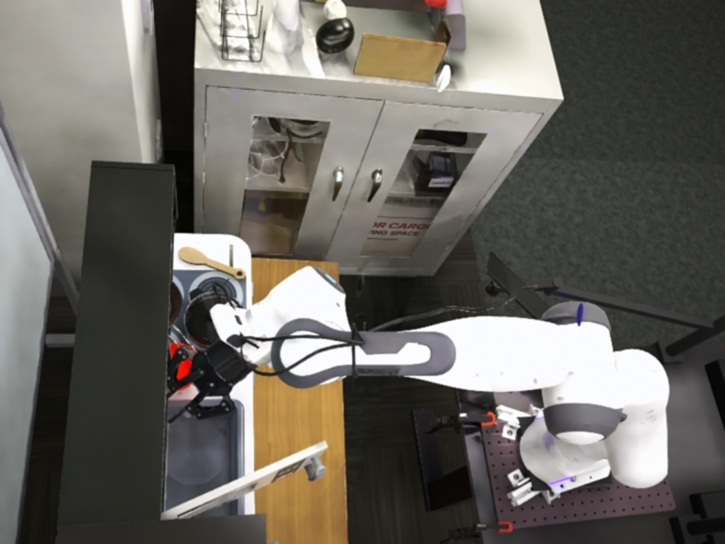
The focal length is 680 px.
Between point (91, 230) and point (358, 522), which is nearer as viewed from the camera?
point (91, 230)

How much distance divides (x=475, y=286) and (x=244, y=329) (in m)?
1.765

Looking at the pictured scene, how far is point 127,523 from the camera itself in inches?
37.66

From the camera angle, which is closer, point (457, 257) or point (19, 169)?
point (19, 169)

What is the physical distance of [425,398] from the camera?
2.456m

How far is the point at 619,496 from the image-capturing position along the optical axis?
1.614 metres

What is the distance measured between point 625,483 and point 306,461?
0.592m

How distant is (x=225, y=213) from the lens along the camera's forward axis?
83.18 inches

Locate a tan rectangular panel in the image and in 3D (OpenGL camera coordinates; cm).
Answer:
(397,61), at (8.2, 48.7, -158.1)

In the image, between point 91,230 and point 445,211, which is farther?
point 445,211

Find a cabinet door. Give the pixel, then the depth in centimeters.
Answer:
(438,151), 190.0 centimeters

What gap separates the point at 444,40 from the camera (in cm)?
156.0

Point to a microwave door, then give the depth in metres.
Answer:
(177, 512), 0.990 metres

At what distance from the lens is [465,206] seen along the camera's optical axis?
2191 millimetres

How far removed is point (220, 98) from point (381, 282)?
1166 millimetres

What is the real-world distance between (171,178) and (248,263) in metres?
0.404

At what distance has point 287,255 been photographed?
2404 millimetres

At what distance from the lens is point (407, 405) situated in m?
2.430

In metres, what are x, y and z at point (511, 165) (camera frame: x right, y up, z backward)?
(0.434, 0.310, -1.994)

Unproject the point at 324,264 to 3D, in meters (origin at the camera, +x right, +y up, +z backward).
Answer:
(-0.123, 0.023, -2.204)
